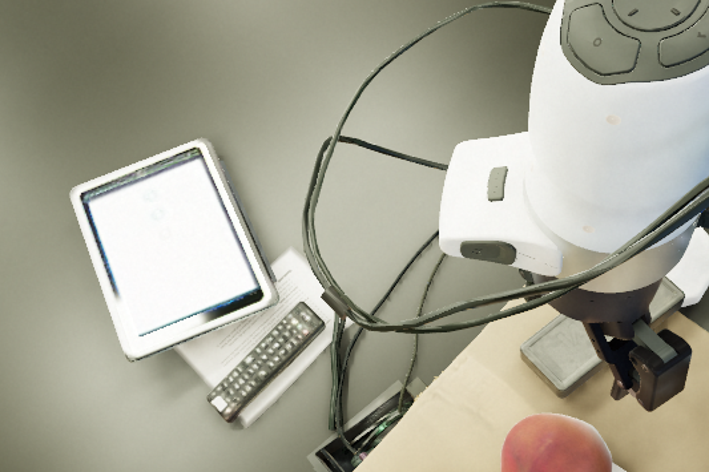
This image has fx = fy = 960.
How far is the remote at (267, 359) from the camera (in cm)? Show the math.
Actual size ≈ 16.6 cm
Endpoints: (216, 410), (315, 312)
Size in pixels = √((315 − 216)² + (410 − 312)²) = 139 px
Depth = focal length × actual size / size in pixels = 960 × 16.6 / 139 = 114.6 cm
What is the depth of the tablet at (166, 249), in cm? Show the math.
Actual size ≈ 20.4 cm
Endpoints: (98, 277), (248, 217)
Size in pixels = √((248 − 98)² + (277 − 217)²) = 162 px
Depth = focal length × actual size / size in pixels = 960 × 20.4 / 162 = 120.9 cm
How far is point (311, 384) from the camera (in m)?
1.140
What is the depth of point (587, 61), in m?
0.370
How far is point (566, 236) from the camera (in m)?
0.466
